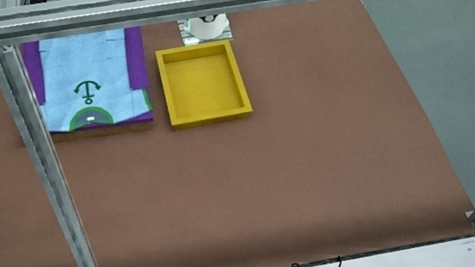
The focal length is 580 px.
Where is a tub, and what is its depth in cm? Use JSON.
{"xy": [203, 67], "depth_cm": 225.6}
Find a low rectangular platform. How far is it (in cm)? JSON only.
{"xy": [120, 127], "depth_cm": 204.7}
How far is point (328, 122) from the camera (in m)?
2.074
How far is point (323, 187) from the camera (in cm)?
191.5
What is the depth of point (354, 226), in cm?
182.4
